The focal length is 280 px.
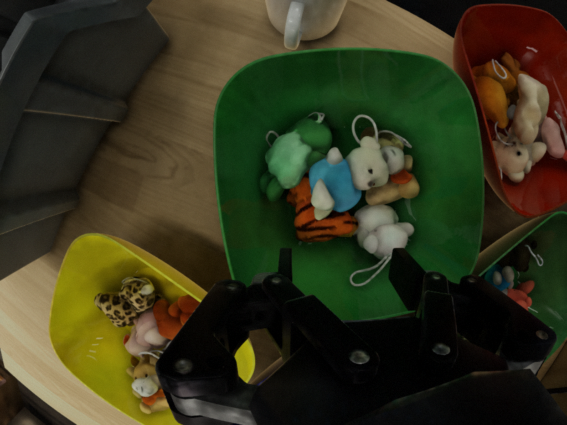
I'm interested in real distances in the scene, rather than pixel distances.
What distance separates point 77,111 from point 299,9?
0.19 meters

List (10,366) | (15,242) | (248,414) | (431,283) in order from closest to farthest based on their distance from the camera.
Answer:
(248,414), (431,283), (15,242), (10,366)

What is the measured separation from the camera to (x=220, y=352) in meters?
0.07

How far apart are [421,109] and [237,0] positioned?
0.22 meters

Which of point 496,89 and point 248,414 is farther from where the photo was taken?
point 496,89

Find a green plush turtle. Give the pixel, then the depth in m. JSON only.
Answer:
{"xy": [283, 172], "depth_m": 0.218}

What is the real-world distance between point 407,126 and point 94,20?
26.3 centimetres

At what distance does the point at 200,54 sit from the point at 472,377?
0.31 metres

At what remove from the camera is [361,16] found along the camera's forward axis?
0.780 feet

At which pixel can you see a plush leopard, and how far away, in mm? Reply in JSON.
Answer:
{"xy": [133, 289], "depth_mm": 251}

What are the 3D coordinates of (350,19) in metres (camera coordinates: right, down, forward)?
(0.069, -0.199, 0.239)

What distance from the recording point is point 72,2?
106 millimetres

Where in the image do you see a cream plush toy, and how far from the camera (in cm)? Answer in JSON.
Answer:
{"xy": [530, 123], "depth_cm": 18.4}

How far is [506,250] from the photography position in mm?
187

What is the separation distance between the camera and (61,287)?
0.21 meters

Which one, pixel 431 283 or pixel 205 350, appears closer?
pixel 205 350

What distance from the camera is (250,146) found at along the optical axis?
221mm

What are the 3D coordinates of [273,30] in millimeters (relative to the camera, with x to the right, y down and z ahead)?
(-10, -182, 243)

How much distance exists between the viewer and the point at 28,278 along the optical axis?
0.956ft

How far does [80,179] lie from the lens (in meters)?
0.27

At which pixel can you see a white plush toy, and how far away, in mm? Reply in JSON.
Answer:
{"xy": [382, 240], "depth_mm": 225}
